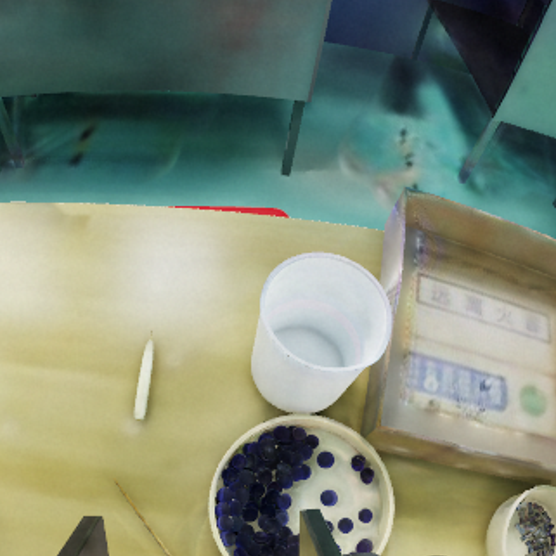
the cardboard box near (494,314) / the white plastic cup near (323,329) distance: 24.2 centimeters
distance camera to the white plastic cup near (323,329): 52.2 centimeters
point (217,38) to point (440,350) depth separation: 66.1 centimeters
